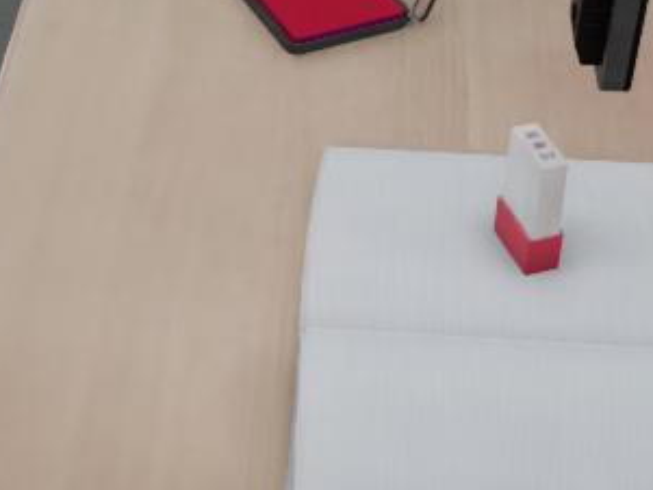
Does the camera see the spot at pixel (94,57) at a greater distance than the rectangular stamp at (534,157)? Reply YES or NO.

YES

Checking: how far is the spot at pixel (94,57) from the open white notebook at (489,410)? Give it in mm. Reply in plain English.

About 357 mm.

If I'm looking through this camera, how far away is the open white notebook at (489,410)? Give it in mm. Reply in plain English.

I'd say 703 mm.

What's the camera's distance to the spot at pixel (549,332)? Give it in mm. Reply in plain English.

Around 768 mm.

